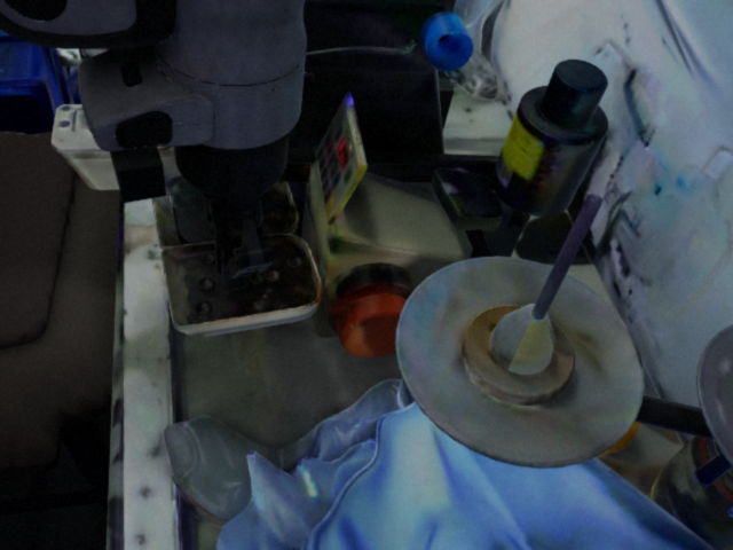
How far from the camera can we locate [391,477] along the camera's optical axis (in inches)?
18.81

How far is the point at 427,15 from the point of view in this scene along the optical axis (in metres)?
0.583

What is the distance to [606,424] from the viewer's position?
13.63 inches

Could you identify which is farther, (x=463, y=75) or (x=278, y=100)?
(x=463, y=75)

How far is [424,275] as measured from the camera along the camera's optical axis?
2.094 ft

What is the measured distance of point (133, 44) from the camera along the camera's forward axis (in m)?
0.353

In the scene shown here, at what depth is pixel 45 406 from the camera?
0.748 metres

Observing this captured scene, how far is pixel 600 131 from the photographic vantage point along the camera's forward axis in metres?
0.561

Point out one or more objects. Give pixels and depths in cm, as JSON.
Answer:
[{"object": "round plate stand", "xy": [527, 405], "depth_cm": 35.3}, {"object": "dark bottle", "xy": [530, 179], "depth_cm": 58.4}]

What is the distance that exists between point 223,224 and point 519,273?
214mm

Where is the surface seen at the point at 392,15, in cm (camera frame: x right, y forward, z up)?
(2.2, 57.8, 21.7)

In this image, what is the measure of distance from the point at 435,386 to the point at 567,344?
0.247ft

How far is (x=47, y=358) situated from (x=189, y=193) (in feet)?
0.930

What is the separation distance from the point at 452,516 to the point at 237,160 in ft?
0.891

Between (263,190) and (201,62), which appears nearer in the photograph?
(201,62)

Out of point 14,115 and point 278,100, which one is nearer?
point 278,100

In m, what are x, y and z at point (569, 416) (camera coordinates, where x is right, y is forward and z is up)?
(0.104, 0.353, -0.072)

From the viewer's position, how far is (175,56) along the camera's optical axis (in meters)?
0.374
